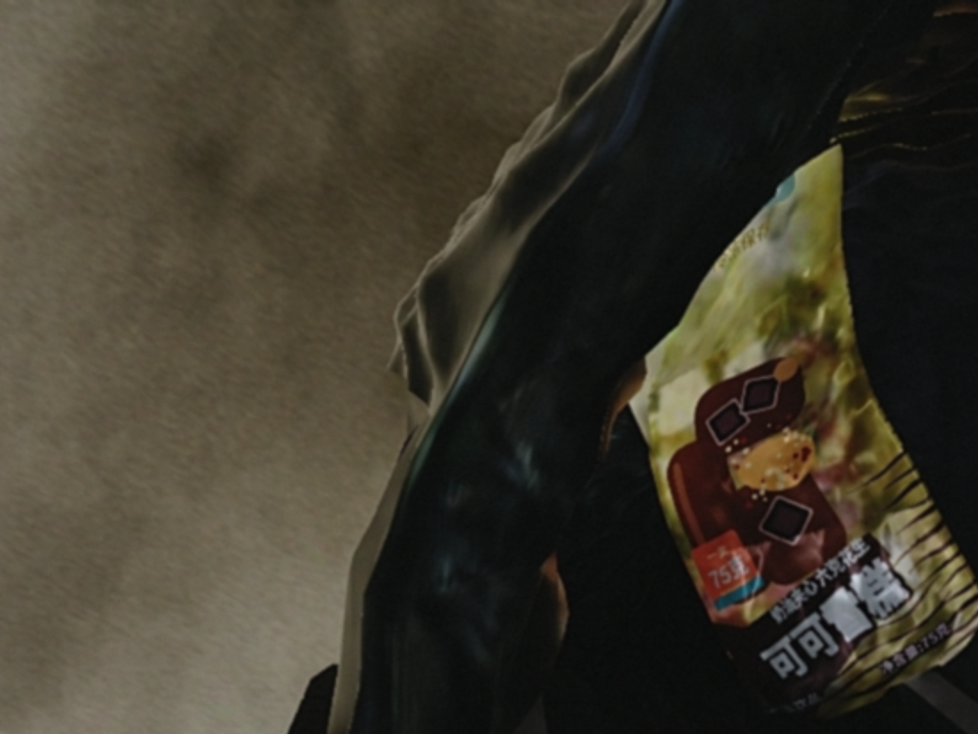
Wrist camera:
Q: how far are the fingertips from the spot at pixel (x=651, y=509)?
23.5 cm
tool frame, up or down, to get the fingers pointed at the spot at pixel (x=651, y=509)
down
